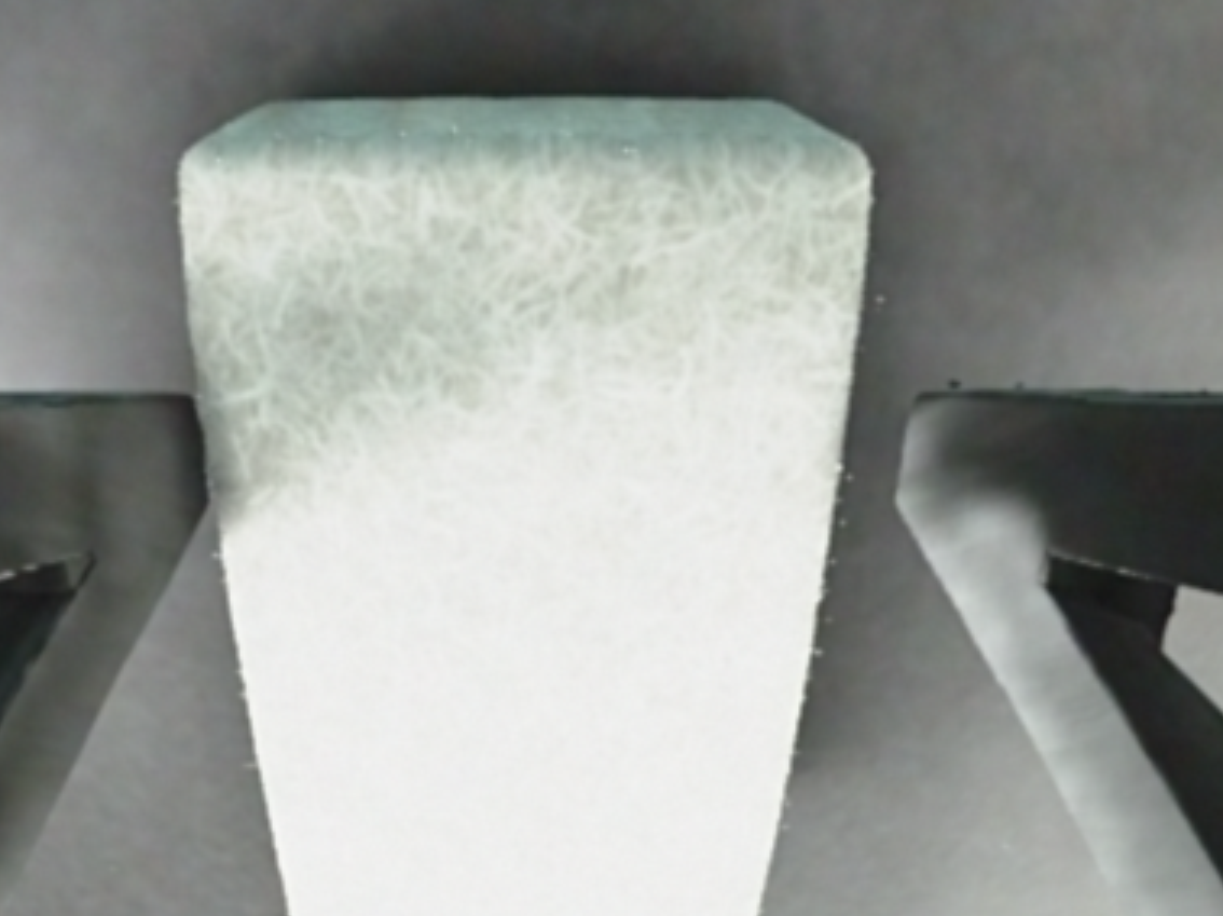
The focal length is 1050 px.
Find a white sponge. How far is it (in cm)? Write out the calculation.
Pixel: (567, 691)
Edges: (220, 540), (827, 540)
Apparent span = 827 − 220 = 607 px
Real span ≈ 5.6 cm
Distance = focal length × real span / apparent span = 1050 × 5.6 / 607 = 9.7 cm
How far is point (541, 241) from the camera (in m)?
0.084
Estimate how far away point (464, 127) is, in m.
0.087
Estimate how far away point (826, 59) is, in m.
0.110
